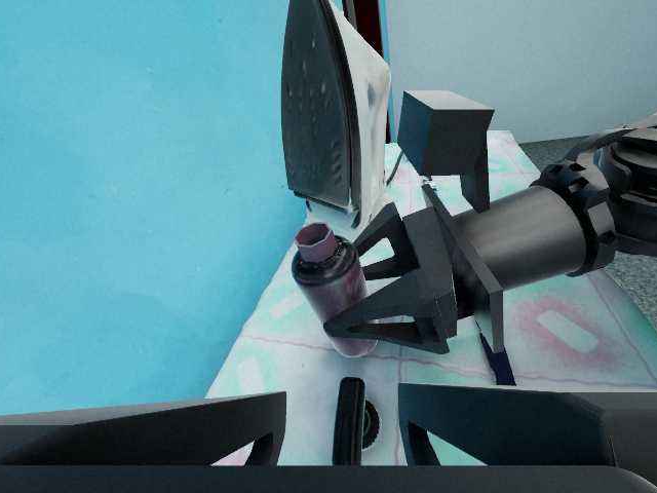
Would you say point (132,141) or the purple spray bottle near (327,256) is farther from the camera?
point (132,141)
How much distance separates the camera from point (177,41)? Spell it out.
two hundred forty-six millimetres
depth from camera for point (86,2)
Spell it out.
one hundred eighty-six millimetres
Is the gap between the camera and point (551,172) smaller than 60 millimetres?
no
